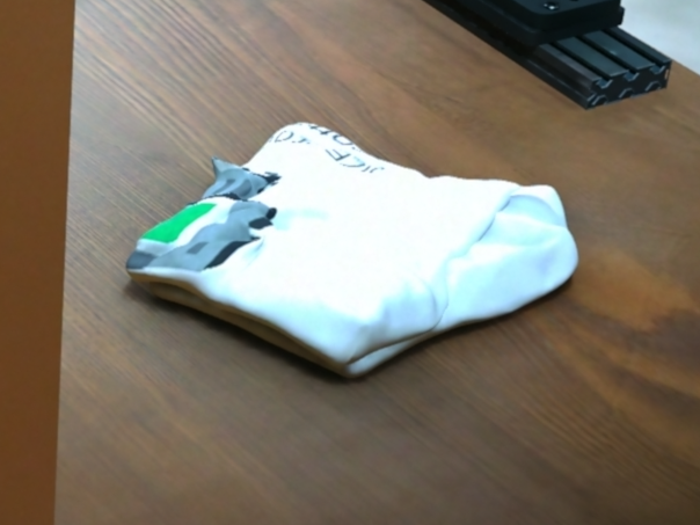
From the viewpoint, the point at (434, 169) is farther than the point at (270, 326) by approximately 18.0 cm.
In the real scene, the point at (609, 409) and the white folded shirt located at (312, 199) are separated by 17.9 cm, point to point.
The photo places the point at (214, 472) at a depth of 104.1 cm.
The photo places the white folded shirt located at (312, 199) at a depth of 116.9 cm.
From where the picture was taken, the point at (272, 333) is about 111.8 cm away.
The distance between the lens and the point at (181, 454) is 105.0 cm.
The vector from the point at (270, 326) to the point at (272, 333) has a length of 0.7 cm.
